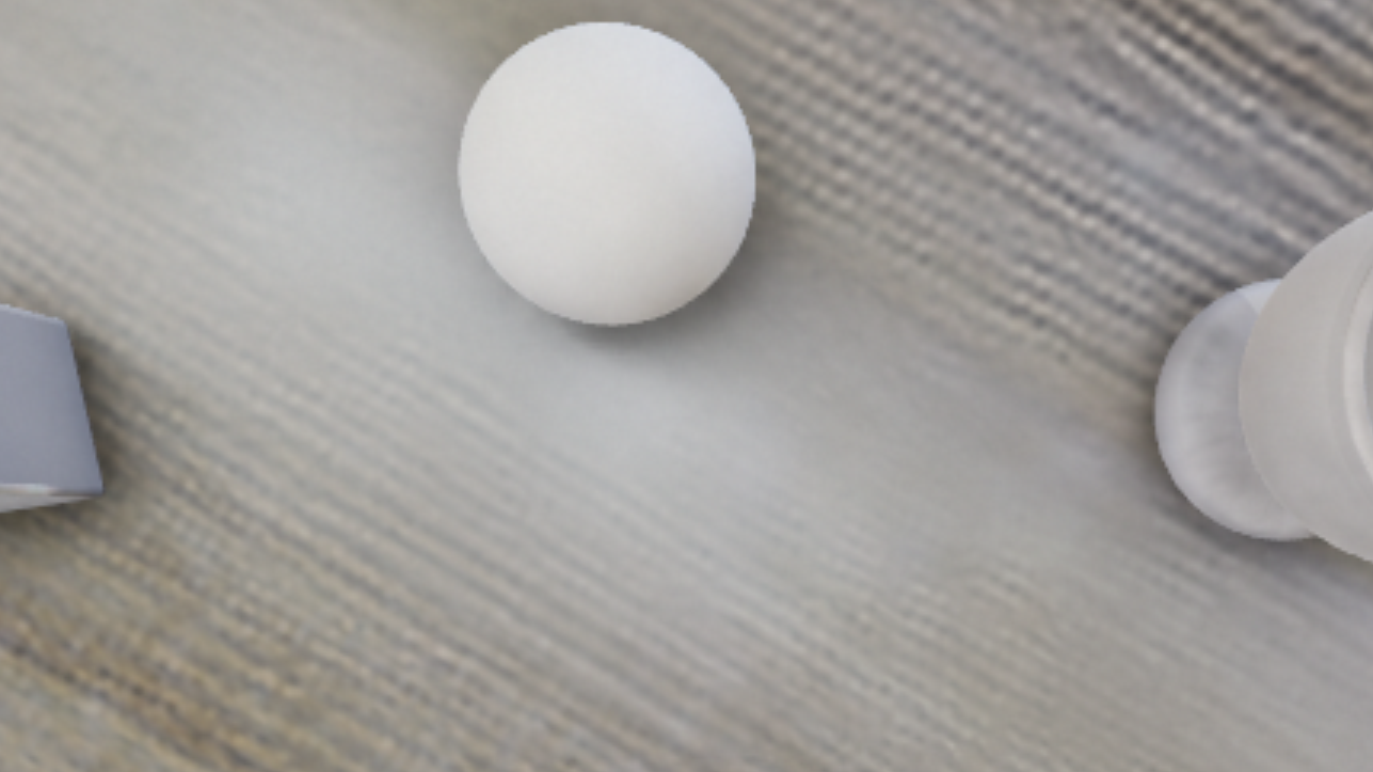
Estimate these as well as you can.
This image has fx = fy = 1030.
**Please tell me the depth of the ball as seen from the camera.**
13.2 cm.

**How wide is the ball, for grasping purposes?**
3.9 cm.

